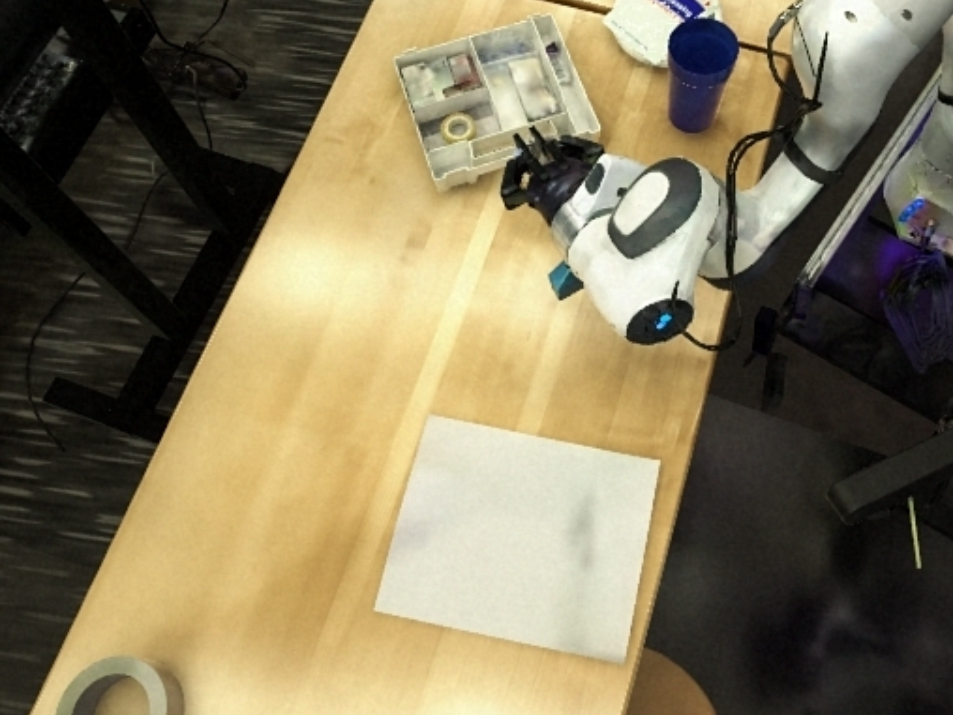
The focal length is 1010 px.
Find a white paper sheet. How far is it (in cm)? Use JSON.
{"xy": [496, 541], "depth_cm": 113.6}
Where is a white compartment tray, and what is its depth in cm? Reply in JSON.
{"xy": [511, 92], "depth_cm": 138.5}
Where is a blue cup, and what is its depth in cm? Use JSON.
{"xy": [708, 47], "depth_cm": 129.8}
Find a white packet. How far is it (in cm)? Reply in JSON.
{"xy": [648, 36], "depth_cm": 139.1}
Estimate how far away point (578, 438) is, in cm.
118.8
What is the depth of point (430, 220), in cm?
130.6
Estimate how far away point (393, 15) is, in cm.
144.2
